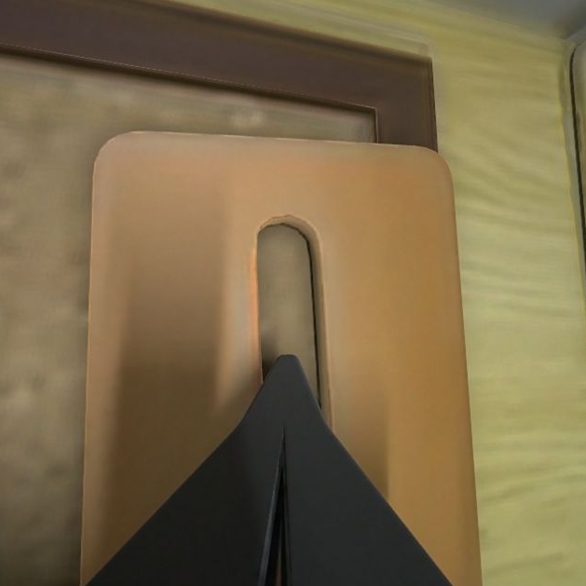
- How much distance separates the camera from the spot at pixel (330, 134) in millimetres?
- Around 151mm.
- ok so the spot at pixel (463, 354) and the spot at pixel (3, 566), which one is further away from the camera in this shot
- The spot at pixel (463, 354).
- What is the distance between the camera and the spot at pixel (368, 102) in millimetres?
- Around 152mm.
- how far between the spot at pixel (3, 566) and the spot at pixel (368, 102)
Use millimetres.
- Around 174mm.
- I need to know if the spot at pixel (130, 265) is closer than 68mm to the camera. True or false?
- False.
